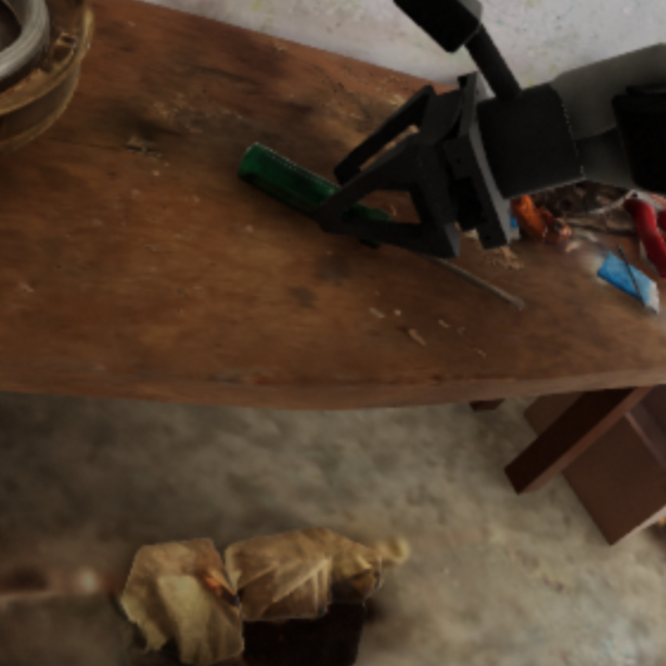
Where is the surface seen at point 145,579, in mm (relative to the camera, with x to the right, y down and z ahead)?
(-200, 254, 671)

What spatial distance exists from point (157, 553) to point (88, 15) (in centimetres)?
53.6

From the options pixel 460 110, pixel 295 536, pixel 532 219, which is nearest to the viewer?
pixel 460 110

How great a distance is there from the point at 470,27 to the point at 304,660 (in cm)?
67.2

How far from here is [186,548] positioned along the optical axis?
69.7 centimetres

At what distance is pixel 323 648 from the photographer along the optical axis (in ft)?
2.423

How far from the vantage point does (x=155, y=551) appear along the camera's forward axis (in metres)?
0.690

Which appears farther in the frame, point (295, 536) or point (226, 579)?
point (295, 536)

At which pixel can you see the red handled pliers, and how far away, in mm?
(641,209), 595 mm

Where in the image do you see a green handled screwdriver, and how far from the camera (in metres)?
[273, 171], 0.390 metres

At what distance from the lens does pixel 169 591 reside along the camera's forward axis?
662mm

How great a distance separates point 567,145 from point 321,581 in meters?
0.587

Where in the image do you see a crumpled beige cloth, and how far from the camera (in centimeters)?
[200,643], 65.8 centimeters

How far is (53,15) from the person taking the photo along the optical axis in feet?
1.089

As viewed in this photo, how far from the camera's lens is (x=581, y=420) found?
915mm

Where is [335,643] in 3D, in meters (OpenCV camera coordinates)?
(-0.013, 0.359, 0.750)

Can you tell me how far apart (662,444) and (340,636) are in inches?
32.30

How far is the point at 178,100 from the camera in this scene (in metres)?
0.425

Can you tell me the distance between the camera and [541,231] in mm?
499

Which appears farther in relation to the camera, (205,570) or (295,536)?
(295,536)
